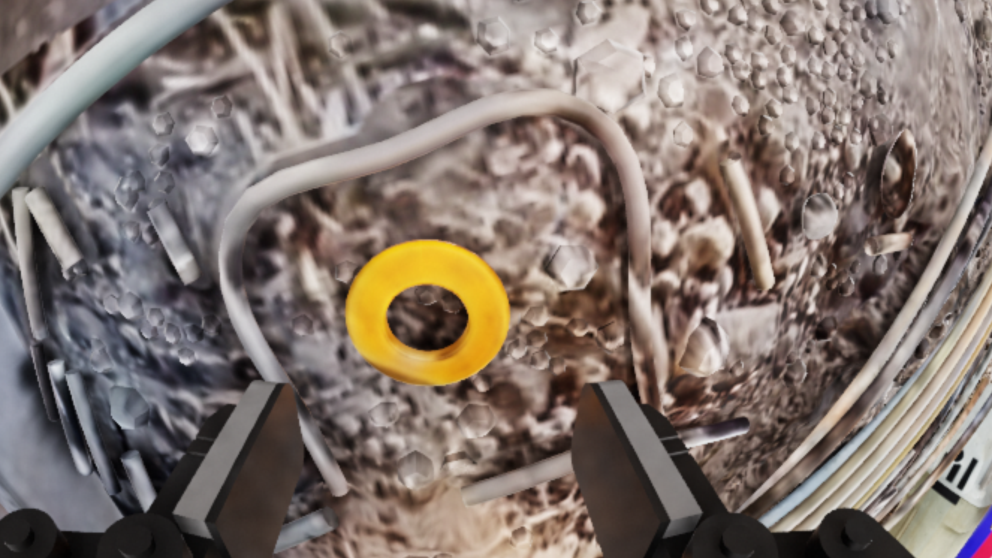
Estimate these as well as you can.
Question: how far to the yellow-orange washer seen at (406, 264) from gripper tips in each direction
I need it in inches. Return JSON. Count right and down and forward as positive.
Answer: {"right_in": -0.3, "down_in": -0.9, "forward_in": 1.2}

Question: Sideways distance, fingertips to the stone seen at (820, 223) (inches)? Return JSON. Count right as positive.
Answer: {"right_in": 4.5}

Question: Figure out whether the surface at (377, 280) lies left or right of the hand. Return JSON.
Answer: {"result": "left"}

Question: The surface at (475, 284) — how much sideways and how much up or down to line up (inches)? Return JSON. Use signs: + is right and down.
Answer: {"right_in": 0.3, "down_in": -0.7}

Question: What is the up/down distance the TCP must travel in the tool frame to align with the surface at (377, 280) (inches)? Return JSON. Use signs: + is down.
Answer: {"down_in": -0.7}

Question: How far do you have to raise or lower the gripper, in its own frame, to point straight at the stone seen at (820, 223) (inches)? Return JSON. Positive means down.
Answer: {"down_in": -1.3}

